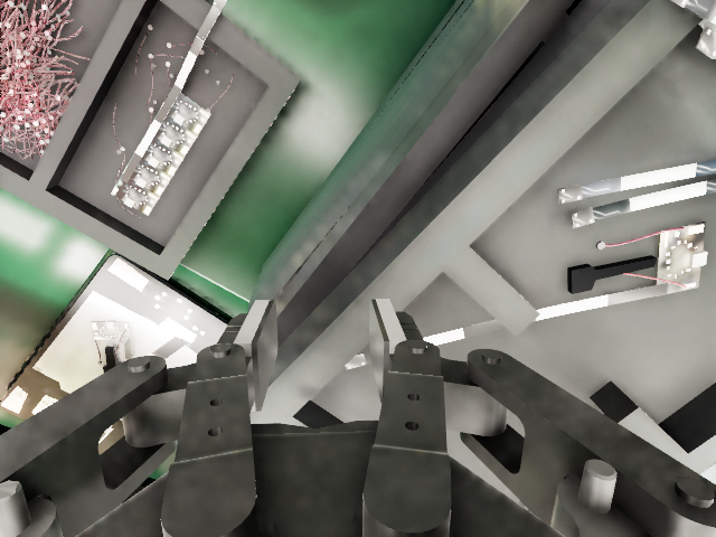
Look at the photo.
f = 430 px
The cabled circuit board at (x=677, y=241) lies ahead of the gripper tips, along the gripper axis, by 5.2 cm.
For alignment with the spot at (x=493, y=331), the direction of travel is right.
Getting the fingertips onto the spot at (x=469, y=210) requires moving 6.0 cm right, 3.8 cm up and 3.0 cm forward.
Projected onto the approach axis, the distance from the fingertips to the spot at (x=493, y=331) comes to 5.8 cm.
Along the gripper's pointing direction, the spot at (x=613, y=236) lies ahead of the fingertips by 5.4 cm.
